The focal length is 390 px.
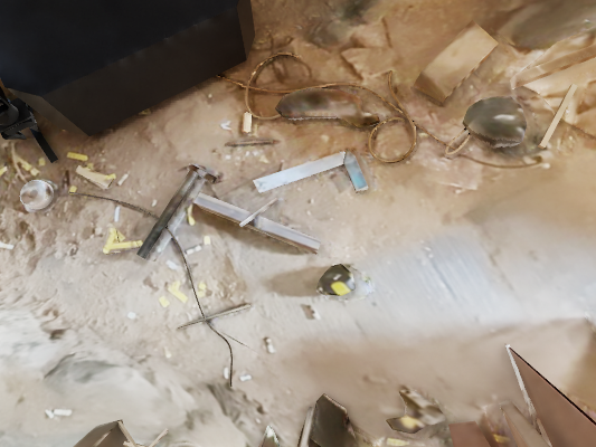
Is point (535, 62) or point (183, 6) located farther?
point (535, 62)

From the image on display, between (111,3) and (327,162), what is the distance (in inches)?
25.30

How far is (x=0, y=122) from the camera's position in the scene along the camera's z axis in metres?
0.947

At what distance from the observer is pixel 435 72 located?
3.510 feet

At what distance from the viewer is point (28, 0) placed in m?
0.910

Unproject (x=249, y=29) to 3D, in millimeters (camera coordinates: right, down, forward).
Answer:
(-132, -533, 1070)

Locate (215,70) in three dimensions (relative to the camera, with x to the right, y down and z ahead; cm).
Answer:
(-23.1, -42.6, 108.9)

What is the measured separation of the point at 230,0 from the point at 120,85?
1.101 ft

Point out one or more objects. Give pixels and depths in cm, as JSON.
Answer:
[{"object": "grey bar", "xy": [276, 229], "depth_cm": 99.0}, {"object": "board", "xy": [522, 434], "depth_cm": 78.6}]

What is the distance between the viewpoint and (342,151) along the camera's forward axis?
1.092 metres

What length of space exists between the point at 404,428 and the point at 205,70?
3.423ft

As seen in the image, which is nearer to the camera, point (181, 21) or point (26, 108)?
point (181, 21)

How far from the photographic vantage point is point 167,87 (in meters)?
1.049

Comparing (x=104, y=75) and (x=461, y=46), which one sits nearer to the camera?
(x=104, y=75)

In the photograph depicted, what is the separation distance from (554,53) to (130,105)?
121.8cm

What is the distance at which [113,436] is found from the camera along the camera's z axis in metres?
0.722

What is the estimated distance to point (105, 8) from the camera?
90.9 cm

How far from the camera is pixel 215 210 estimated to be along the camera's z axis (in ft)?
3.237
